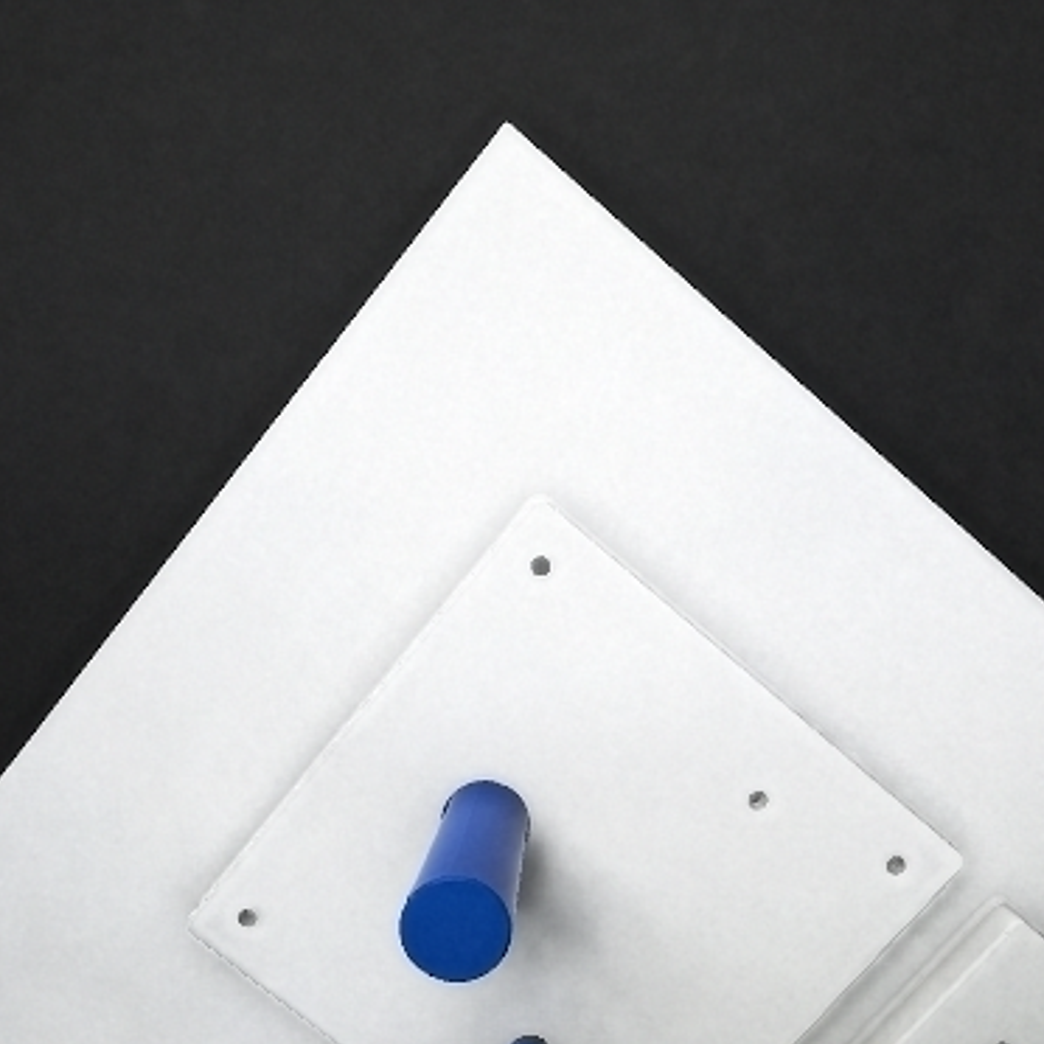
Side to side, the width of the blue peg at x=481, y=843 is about 1.5 centimeters.
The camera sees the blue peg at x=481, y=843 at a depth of 12.1 centimeters.
